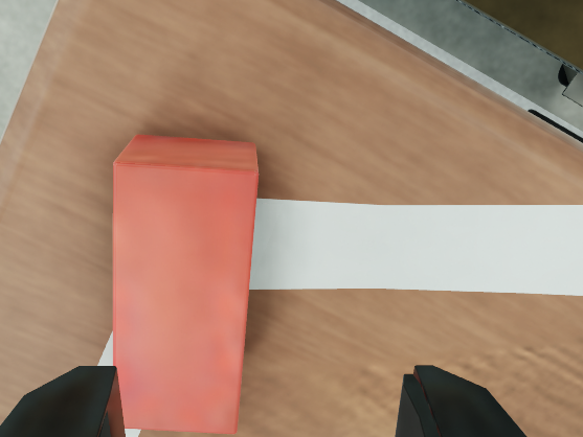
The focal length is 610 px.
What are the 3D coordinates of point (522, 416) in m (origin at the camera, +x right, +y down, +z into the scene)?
(0.064, 0.055, 0.173)

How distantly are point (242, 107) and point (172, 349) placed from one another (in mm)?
56

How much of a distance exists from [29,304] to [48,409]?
83 mm

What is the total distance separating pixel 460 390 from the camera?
82mm

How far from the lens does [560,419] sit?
6.86 inches

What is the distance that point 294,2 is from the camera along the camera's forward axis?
0.439 ft

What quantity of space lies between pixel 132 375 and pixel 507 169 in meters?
0.099

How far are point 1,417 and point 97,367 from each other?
99mm

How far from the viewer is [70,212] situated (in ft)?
0.471

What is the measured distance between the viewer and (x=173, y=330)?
4.96 inches

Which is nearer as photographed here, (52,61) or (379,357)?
(52,61)

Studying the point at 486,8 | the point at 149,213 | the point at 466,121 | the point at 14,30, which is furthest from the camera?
the point at 14,30

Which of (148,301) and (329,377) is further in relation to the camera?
(329,377)

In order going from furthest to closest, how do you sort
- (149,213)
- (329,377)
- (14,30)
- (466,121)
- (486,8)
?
(14,30) > (486,8) > (329,377) > (466,121) > (149,213)

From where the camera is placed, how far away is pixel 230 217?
119mm

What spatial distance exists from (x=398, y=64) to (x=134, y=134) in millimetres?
62

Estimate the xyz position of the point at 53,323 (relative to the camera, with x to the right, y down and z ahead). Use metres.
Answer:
(-0.061, 0.027, 0.153)

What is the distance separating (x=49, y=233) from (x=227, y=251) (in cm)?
5.2

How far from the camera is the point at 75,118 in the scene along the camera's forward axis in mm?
136

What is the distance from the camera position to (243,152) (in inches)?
5.12

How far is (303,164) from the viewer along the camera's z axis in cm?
14.4

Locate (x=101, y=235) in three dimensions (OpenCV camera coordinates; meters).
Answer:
(-0.047, 0.004, 0.146)

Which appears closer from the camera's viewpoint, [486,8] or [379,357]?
[379,357]
